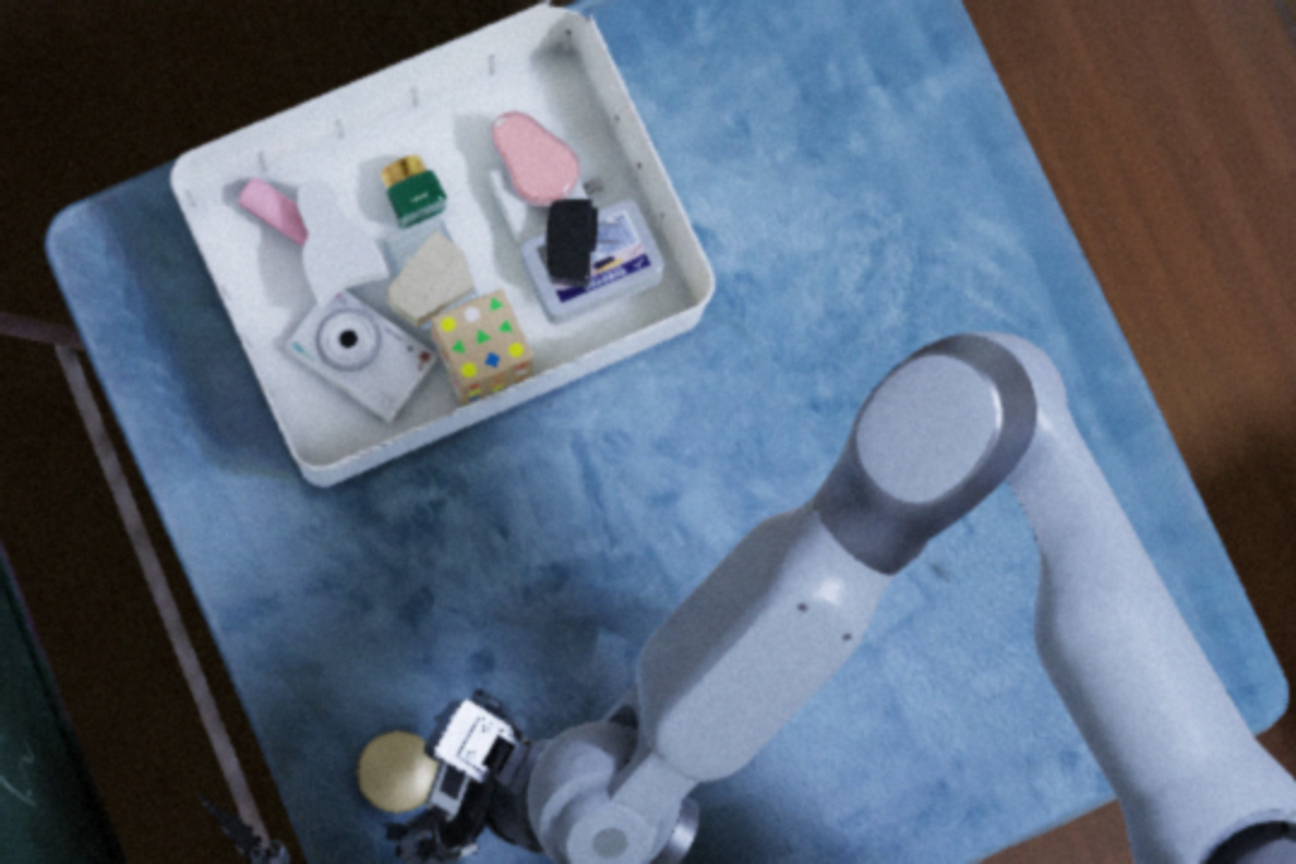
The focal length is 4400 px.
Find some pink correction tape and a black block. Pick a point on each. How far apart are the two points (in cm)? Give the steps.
Pink correction tape: at (558, 166), depth ≈ 313.6 cm
Black block: at (567, 226), depth ≈ 311.4 cm
Difference in the image plane ≈ 4.4 cm
Depth difference = 313.6 - 311.4 = 2.2 cm
Total distance = √(difference in the image plane² + depth difference²) = √(4.4² + 2.2²) = 4.9 cm
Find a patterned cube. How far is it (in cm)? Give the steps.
Location: (478, 342)
Opposite edges: (444, 363), (521, 328)
Size in the image = √((521 - 444)² + (363 - 328)²) = 85 px
Physical size ≈ 6.1 cm
Distance from the camera = focal length · physical size / size in the image = 4400 · 6.1 / 85 = 315.8 cm
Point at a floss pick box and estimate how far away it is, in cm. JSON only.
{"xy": [608, 282], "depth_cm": 313.1}
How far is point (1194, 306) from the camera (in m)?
3.913
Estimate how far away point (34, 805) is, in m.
3.096
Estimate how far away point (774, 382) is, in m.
3.159
